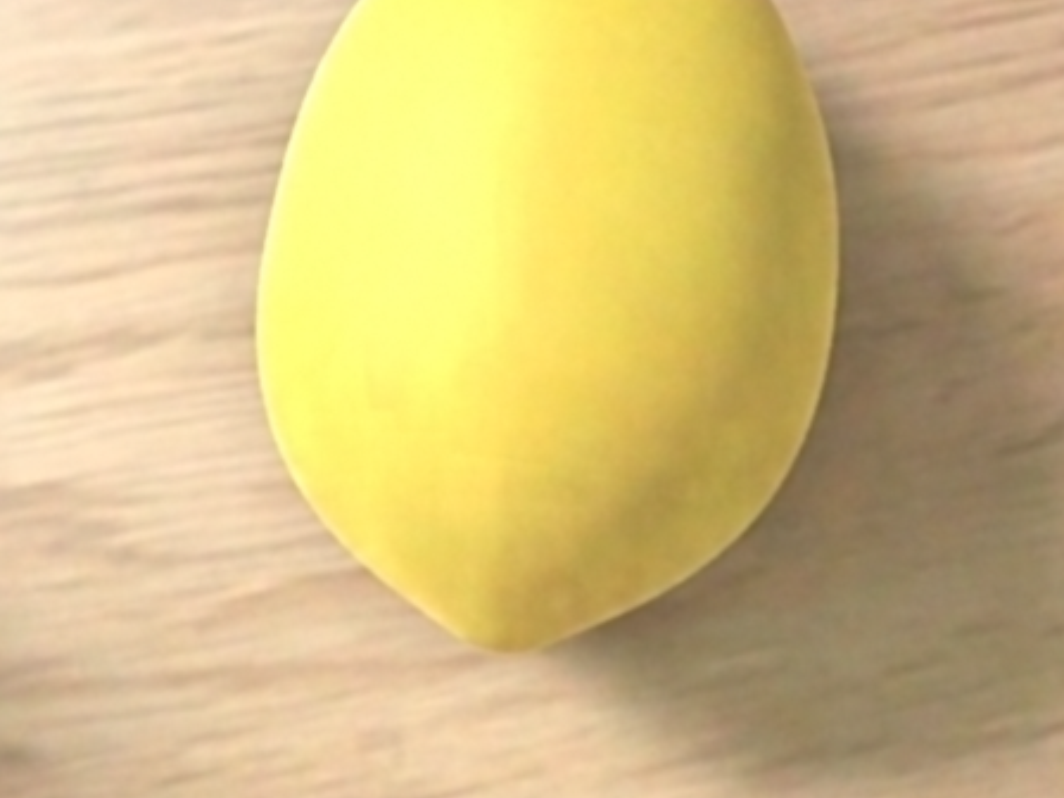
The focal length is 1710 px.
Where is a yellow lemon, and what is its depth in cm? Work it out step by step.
Pixel: (528, 328)
Endpoints: (261, 380), (826, 138)
Span in pixels = √((826 − 261)² + (380 − 138)²) = 615 px
Actual span ≈ 6.7 cm
Distance from the camera = focal length × actual span / span in pixels = 1710 × 6.7 / 615 = 18.6 cm
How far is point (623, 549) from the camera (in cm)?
18.3
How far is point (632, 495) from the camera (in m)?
0.178
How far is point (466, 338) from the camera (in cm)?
17.1
